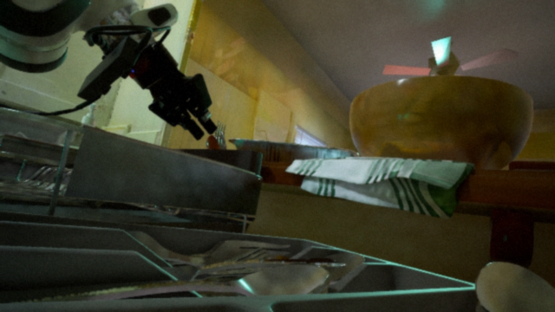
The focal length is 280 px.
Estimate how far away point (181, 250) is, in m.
0.25
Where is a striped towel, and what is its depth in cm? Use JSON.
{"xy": [421, 186], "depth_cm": 33.6}
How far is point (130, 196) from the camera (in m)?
0.28
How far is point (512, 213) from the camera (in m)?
0.30
